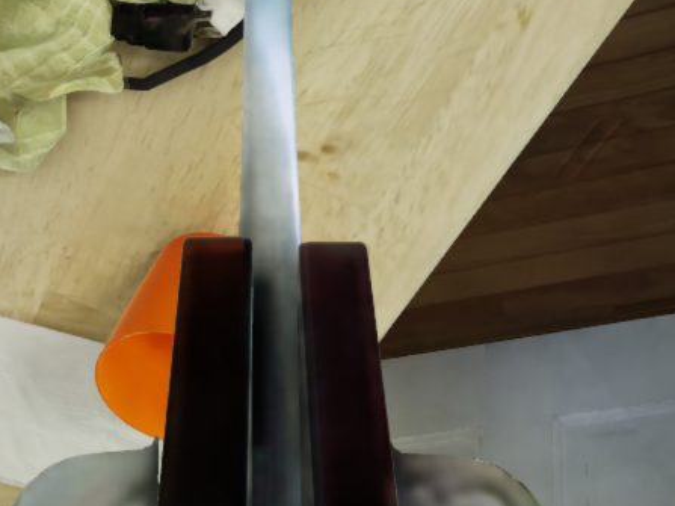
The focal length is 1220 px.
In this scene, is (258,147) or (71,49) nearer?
(258,147)

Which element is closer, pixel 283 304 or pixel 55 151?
pixel 283 304

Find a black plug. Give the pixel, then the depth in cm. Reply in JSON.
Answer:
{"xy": [150, 27], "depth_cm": 51.4}

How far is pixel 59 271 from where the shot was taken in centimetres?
64.3

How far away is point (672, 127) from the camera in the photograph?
5.309ft

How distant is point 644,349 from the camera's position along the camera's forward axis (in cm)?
177.7

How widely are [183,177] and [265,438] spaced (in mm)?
480

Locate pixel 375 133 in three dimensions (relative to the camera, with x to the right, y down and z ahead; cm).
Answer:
(1.7, -5.5, 55.9)

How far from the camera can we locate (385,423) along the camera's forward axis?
0.332 ft

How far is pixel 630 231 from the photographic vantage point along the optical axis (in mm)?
1738

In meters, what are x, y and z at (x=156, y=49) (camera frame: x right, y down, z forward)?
(-0.078, -0.088, 0.520)

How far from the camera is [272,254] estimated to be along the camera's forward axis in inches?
5.00

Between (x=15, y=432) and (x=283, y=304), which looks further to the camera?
(x=15, y=432)

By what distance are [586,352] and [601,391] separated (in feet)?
0.274

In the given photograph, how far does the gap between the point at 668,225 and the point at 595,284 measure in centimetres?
14.5

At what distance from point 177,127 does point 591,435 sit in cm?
124.2

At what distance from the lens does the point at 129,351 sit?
59.8 centimetres

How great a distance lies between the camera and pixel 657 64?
156.0 centimetres
